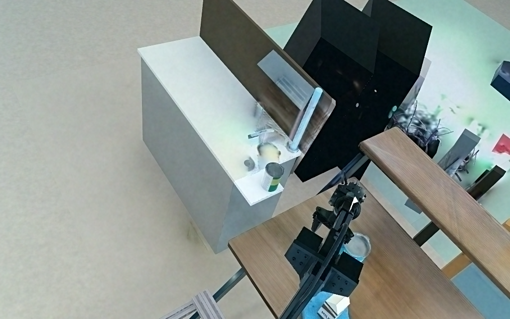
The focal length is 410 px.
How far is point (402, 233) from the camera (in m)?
1.097
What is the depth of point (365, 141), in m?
1.157
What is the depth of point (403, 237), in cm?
109.1
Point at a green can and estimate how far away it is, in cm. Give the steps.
Pixel: (269, 176)
Endpoints: (265, 190), (277, 163)
Size in pixels = √((277 - 265)² + (190 - 163)²) = 30 px
True size ≈ 9.9 cm
Depth = focal length × true size / size in pixels = 410 × 9.9 / 30 = 135.3 cm
